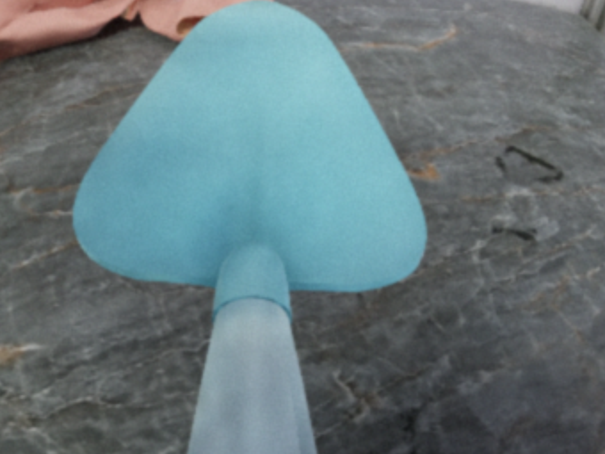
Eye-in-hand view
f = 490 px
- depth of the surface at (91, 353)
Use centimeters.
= 18.7
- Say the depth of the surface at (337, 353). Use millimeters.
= 197
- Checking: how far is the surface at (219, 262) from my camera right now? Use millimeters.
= 93
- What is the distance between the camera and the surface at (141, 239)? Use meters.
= 0.092
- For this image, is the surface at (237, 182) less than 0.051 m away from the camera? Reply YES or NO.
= NO
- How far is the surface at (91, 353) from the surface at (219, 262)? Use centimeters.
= 12.7
